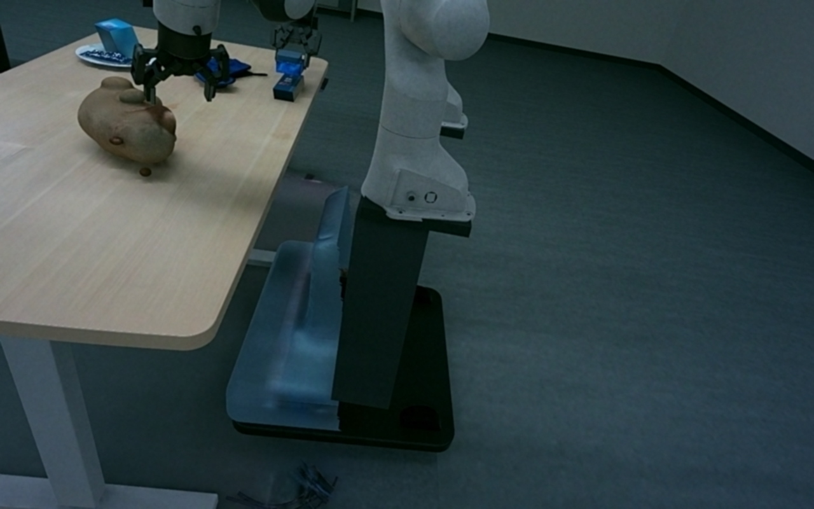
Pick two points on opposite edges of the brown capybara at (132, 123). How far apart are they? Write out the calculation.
Physical span ~ 18.3 cm
Edge pixels: (85, 97), (174, 147)
Apparent span = sqrt((174 - 85)**2 + (147 - 97)**2) = 102 px
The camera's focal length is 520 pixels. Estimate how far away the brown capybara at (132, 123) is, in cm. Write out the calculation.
Depth = focal length * physical span / apparent span = 520 * 18.3 / 102 = 93.3 cm
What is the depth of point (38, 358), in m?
0.885
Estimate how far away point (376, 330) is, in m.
1.118
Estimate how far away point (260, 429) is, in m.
1.314
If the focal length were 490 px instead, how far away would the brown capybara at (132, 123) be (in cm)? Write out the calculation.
Depth = focal length * physical span / apparent span = 490 * 18.3 / 102 = 87.9 cm
